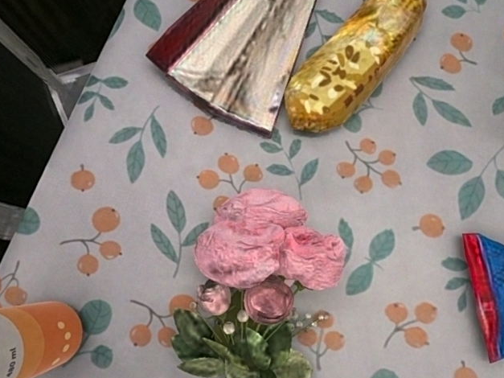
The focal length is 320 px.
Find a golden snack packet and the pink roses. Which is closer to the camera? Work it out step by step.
Golden snack packet: at (339, 95), depth: about 32.6 cm
Pink roses: at (243, 247), depth: about 21.8 cm
Compare the depths: 21.8 < 32.6
Answer: pink roses
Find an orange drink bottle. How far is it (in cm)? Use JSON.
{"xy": [29, 339], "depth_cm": 24.4}
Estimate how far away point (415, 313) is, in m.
0.329
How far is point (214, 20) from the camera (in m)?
0.342
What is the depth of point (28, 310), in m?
0.268
